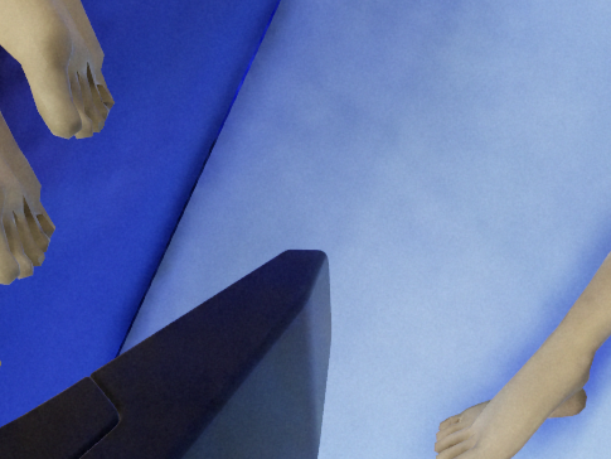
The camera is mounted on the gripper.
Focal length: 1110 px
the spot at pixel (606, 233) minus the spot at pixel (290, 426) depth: 166 millimeters
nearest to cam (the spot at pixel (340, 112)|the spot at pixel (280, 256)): The spot at pixel (280, 256)
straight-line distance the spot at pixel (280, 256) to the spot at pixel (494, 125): 167 millimeters
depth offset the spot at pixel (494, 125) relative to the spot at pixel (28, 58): 111 millimeters
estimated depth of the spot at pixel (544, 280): 263 millimeters
